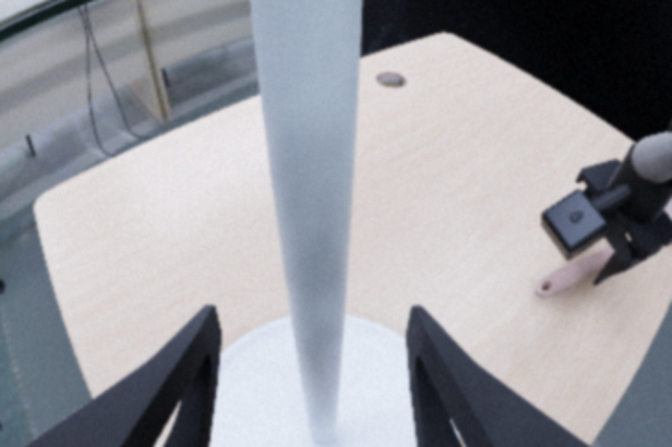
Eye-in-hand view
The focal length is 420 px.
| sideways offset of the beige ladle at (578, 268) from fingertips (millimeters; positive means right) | +271 |
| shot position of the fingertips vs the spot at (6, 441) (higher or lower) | higher |
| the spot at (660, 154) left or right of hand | right |
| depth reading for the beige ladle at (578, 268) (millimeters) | 379 |
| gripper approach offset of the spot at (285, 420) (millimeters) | 76 |
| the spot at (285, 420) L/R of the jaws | left |
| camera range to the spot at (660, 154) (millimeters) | 239 |
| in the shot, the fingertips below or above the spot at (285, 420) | above |
